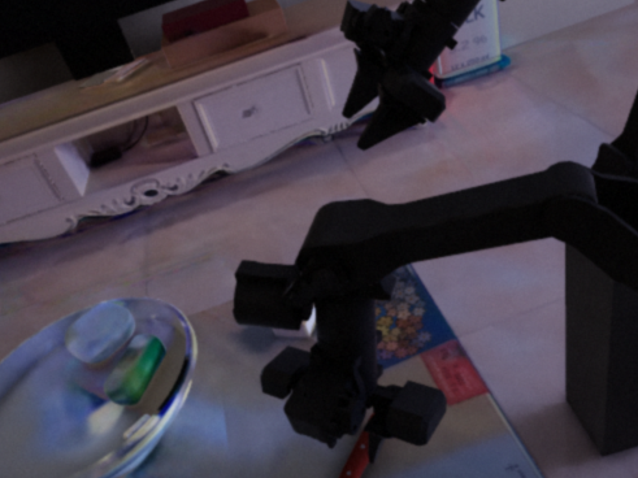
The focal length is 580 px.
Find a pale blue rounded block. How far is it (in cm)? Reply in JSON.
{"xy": [86, 335], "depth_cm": 77.1}
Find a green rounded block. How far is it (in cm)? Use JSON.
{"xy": [138, 372], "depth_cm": 71.4}
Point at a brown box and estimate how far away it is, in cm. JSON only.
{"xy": [264, 22], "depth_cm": 203.5}
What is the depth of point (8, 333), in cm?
189.5
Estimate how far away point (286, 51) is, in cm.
200.3
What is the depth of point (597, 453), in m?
1.082
